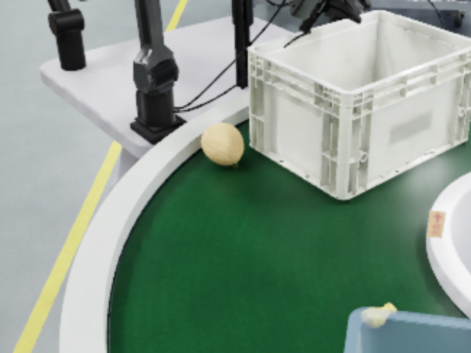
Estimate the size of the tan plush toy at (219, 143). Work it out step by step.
Physical size ≈ 8.6 cm
Edge pixels: (201, 140), (243, 147)
Size in the image = sqrt((243 - 201)^2 + (147 - 140)^2) = 43 px
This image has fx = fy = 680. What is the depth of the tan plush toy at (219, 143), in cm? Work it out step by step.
Distance from the camera = focal length * physical size / size in the image = 680 * 8.6 / 43 = 136.0 cm
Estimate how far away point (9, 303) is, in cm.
223.6
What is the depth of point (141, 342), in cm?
98.6
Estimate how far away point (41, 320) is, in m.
2.17
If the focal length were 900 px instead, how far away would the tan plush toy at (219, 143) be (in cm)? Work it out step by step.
Distance from the camera = focal length * physical size / size in the image = 900 * 8.6 / 43 = 180.0 cm
